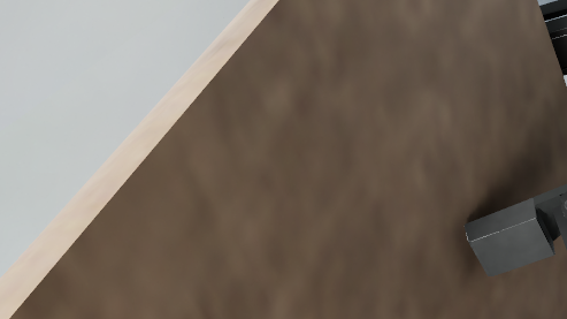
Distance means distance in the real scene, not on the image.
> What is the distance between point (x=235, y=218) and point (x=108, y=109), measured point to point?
About 47.2 cm.
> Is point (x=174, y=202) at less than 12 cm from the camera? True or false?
False.
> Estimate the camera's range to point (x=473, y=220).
About 29.2 cm.
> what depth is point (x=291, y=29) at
About 22.9 cm.
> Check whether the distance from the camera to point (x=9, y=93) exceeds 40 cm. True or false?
True.
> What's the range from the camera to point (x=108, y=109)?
About 67.6 cm.
